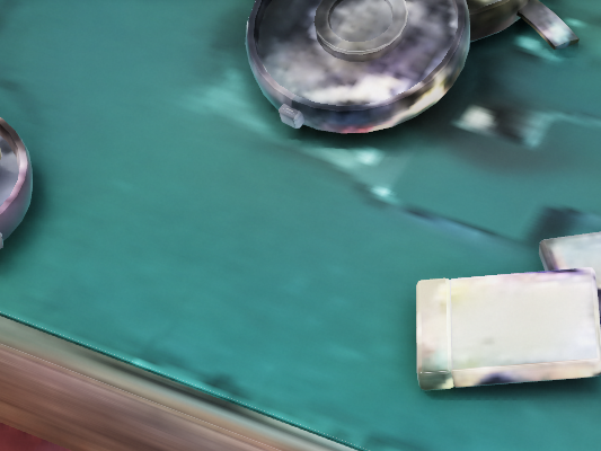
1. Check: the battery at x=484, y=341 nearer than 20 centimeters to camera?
nope
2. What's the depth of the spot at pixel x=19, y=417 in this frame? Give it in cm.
44.7 centimeters
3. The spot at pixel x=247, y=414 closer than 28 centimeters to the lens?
nope
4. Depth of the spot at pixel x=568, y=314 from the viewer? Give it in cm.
42.4 centimeters
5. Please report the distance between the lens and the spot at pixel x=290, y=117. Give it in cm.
46.9 centimeters
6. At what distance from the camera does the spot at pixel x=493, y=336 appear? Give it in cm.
42.3 centimeters
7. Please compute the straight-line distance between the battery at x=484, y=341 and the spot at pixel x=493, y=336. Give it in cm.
0.2 centimeters
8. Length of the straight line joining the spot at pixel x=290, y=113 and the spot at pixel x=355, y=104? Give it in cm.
1.3 centimeters
